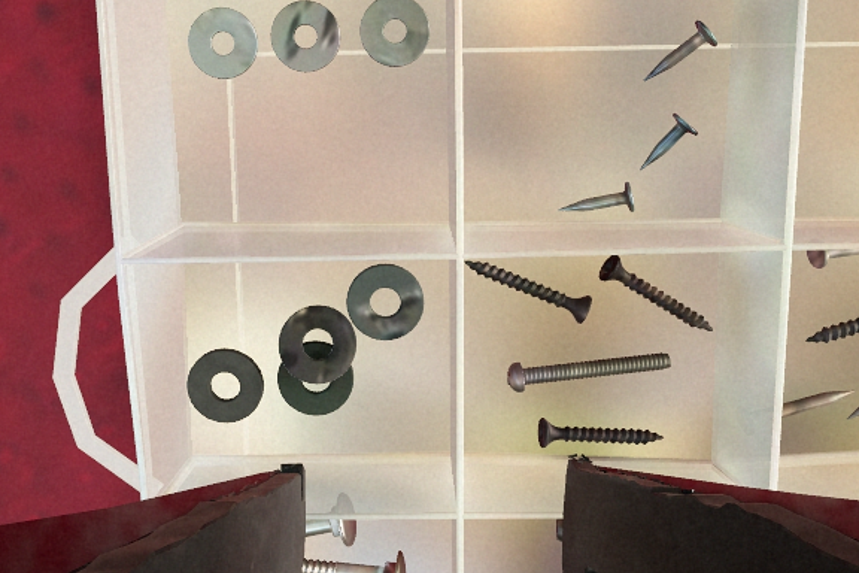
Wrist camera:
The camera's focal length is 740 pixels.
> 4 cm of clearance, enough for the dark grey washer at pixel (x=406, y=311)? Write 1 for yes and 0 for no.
1
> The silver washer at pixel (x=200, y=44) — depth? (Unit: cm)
15 cm
